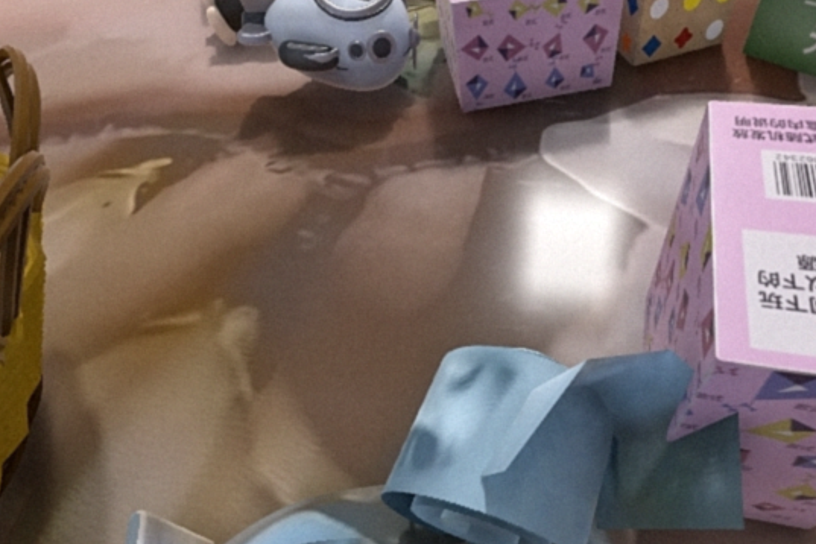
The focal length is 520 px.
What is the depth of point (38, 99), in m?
0.108
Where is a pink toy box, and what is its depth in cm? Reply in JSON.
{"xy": [786, 301], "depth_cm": 8.3}
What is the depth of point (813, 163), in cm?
10.0
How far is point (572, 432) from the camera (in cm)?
10.6
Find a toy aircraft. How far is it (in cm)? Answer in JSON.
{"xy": [341, 38], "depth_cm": 21.8}
